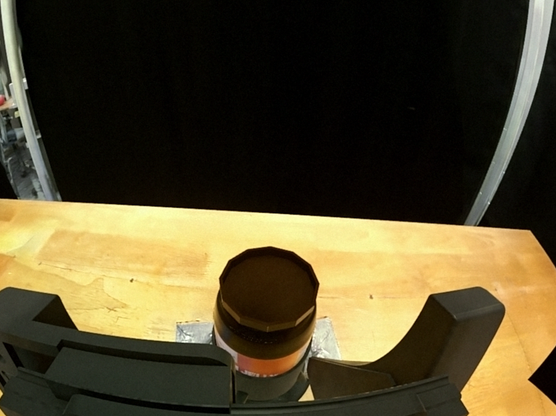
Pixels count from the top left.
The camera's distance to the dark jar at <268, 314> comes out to 155 mm.
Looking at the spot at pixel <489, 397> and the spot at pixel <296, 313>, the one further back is the spot at pixel <489, 397>.
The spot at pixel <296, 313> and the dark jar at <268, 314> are 16 mm apart.
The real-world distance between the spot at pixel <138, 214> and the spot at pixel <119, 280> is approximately 133 mm.
